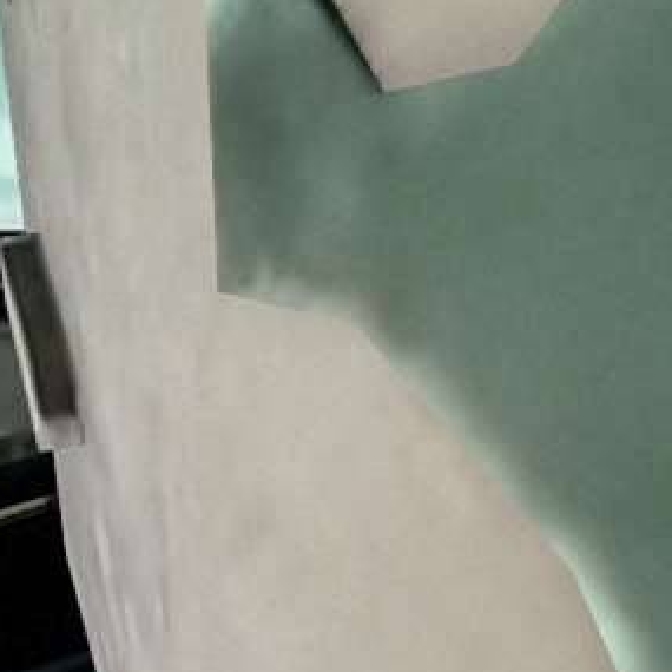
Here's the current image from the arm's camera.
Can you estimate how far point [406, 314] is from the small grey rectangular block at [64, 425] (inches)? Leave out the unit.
23.2
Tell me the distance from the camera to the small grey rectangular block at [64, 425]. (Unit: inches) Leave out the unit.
28.7
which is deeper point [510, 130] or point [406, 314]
point [406, 314]
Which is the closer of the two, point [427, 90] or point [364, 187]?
point [427, 90]
